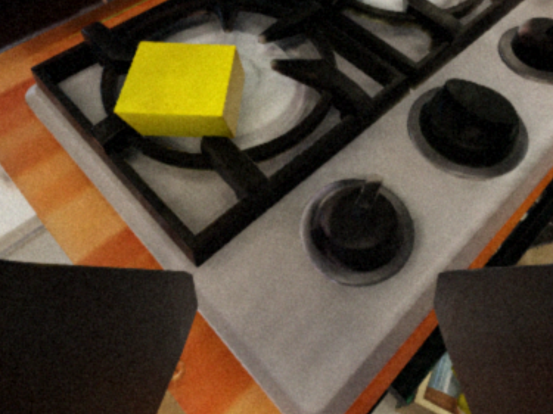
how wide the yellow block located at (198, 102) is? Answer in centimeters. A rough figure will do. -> 5cm wide.
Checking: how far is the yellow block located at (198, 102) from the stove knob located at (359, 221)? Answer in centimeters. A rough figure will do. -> ~8cm
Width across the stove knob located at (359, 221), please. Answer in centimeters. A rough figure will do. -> About 4cm, judging by the image.
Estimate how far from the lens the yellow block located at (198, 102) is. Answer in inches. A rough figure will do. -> Close to 6in.
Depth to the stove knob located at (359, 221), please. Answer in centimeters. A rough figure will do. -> 17cm or so.
